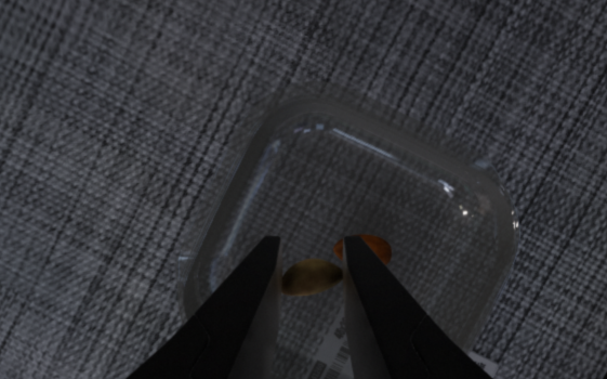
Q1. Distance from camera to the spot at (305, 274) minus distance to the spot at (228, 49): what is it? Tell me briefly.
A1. Approximately -0.045 meters.

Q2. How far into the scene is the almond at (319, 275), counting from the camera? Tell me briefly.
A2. 0.118 meters from the camera.

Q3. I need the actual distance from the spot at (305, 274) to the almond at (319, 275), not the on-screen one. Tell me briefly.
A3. My estimate is 0.004 meters.

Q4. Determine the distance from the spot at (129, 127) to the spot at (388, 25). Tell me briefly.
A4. I'd say 0.097 meters.

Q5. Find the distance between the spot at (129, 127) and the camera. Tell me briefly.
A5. Somewhere near 0.166 meters.

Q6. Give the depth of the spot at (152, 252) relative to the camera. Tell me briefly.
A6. Estimated at 0.171 meters.

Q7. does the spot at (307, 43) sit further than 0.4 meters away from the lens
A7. No

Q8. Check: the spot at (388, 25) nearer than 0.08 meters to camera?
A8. No

